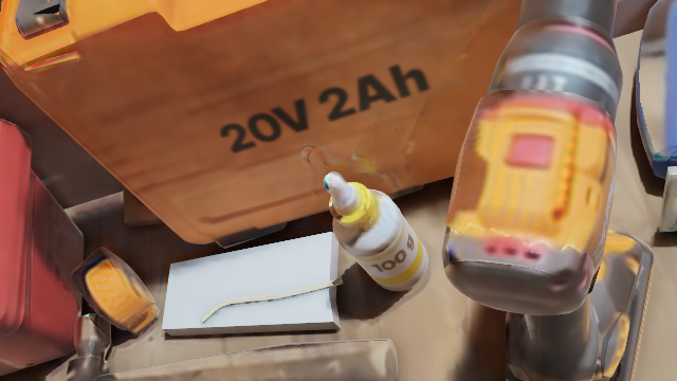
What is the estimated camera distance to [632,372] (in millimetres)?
413

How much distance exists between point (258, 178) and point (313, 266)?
82 mm

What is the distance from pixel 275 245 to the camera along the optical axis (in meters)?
0.559

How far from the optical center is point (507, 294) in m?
0.283

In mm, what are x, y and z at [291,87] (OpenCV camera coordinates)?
(-28, -61, 431)

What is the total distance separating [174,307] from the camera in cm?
56.2

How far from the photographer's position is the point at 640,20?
0.554 meters

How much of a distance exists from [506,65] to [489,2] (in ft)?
0.309

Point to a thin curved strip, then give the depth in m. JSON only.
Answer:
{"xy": [302, 292], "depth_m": 0.525}

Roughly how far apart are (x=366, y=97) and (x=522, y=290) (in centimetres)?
20.4

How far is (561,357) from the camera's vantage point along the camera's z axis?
377 millimetres

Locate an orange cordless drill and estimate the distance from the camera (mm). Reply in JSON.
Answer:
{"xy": [563, 267], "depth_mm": 261}

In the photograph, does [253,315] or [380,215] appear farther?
[253,315]

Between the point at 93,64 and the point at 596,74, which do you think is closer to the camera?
the point at 596,74

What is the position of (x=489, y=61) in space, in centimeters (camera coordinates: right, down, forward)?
(9.0, -7.7, 43.2)

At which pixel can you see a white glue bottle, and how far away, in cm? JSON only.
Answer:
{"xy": [383, 230], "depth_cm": 44.8}

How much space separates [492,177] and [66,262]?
439mm

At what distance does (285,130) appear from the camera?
464 mm

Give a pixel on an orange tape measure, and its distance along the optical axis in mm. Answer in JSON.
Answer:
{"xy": [94, 279], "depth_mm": 552}

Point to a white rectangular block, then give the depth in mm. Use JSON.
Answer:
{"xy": [262, 270], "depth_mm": 551}

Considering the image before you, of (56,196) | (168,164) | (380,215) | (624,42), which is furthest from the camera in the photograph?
(56,196)

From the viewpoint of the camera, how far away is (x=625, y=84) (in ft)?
1.781
